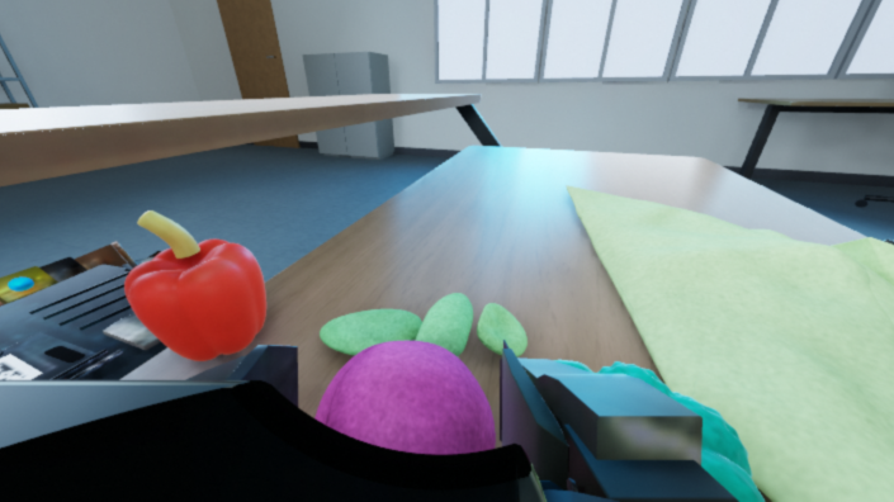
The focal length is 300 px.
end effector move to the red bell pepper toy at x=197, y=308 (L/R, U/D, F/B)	8.5 cm left, 0.9 cm up, 4.2 cm forward
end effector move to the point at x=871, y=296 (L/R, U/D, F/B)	20.8 cm right, 0.9 cm up, 6.2 cm forward
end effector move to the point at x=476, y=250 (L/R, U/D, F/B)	3.9 cm right, 1.9 cm up, 16.5 cm forward
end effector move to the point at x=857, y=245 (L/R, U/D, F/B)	26.9 cm right, 2.8 cm up, 11.1 cm forward
